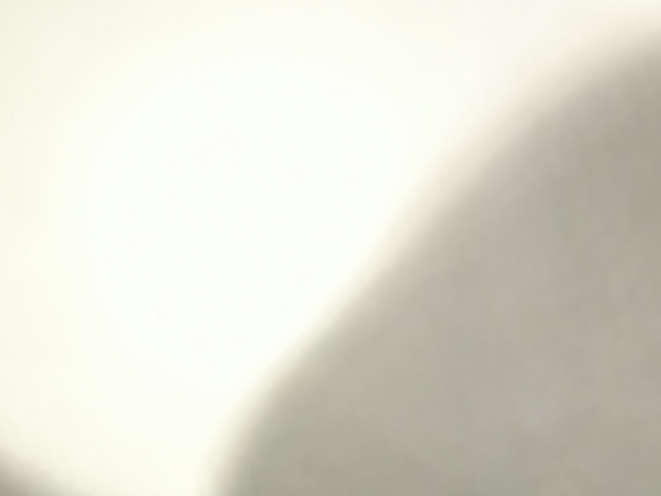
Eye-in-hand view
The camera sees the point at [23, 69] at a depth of 0.073 m.
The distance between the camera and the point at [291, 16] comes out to 0.072 m.
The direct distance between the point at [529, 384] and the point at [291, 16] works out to 0.054 m.
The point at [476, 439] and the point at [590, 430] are 0.016 m apart.
